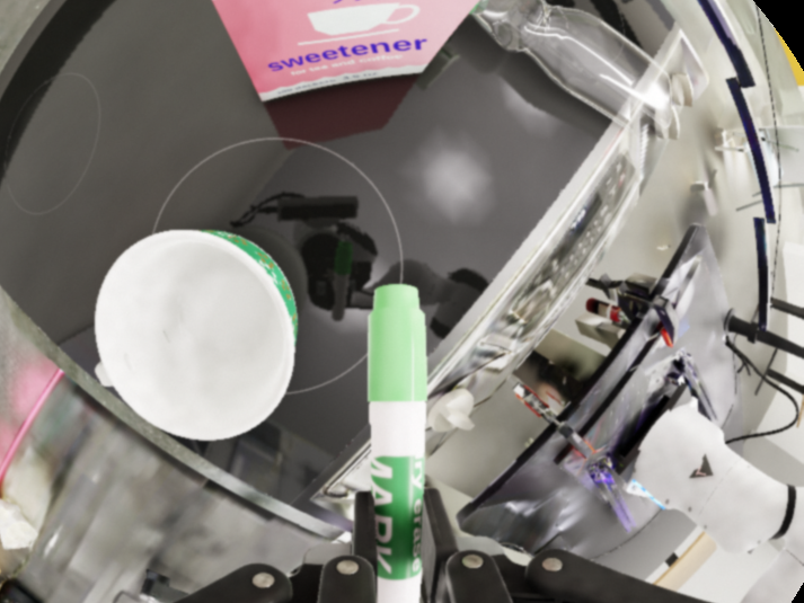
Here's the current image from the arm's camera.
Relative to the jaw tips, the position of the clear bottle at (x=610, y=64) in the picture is higher.
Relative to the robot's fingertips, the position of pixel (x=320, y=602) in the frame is lower.
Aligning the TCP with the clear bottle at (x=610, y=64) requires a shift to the right.
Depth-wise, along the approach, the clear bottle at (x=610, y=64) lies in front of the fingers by 7.8 cm.
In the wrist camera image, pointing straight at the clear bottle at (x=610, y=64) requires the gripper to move up.
